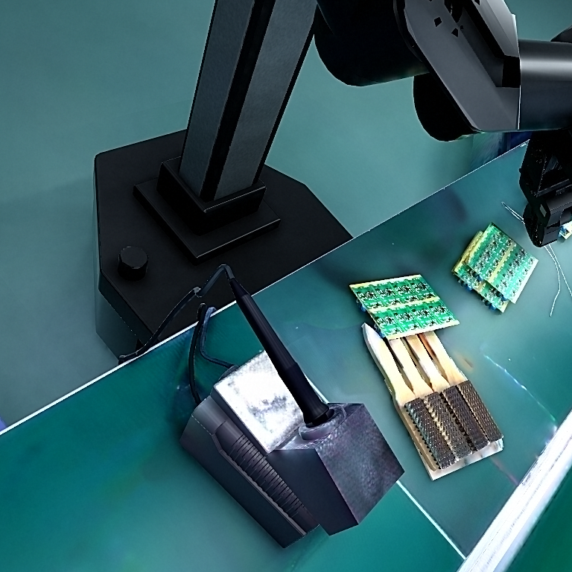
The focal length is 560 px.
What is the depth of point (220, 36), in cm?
89.4
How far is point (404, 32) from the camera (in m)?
0.346
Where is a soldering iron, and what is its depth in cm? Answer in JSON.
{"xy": [289, 372], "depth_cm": 44.7}
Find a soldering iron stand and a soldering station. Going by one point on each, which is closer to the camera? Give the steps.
Soldering iron stand: at (337, 469), depth ≈ 43.8 cm
Soldering station: at (218, 438), depth ≈ 48.7 cm
Comparison: 43.8 < 48.7
Closer to the camera: soldering iron stand
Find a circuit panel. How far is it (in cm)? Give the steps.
Location: (509, 256)
Edges: (475, 243), (525, 284)
Size in the image = √((525 − 475)² + (284 − 243)²) = 65 px
Real size ≈ 9.8 cm
Distance = focal length × real size / size in the image = 560 × 9.8 / 65 = 84.4 cm
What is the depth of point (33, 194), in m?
1.436
